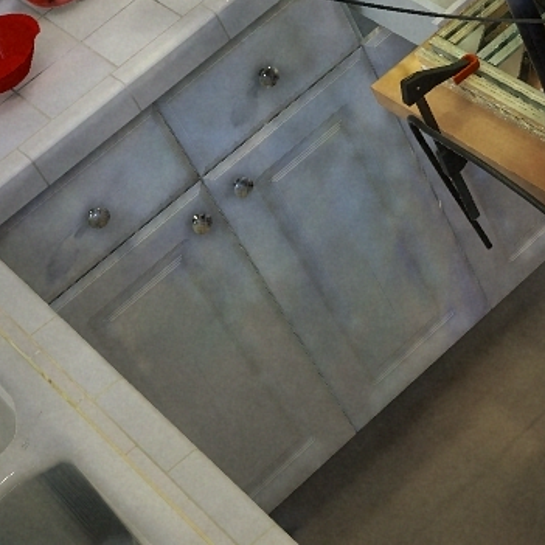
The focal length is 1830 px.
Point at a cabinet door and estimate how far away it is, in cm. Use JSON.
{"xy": [351, 291], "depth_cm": 282.8}
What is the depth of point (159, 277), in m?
2.576
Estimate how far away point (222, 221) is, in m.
2.613
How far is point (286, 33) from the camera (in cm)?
255.2
